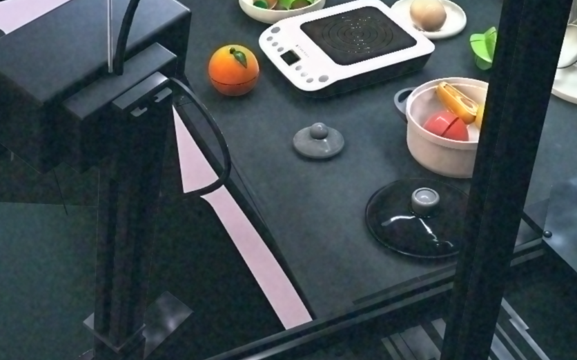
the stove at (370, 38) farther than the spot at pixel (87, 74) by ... 67.8 centimeters
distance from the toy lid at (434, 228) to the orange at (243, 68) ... 31.0 centimeters
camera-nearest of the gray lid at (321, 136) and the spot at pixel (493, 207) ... The spot at pixel (493, 207)
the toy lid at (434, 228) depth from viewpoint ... 79.4 centimeters
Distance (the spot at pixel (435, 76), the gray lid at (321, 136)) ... 20.8 centimeters
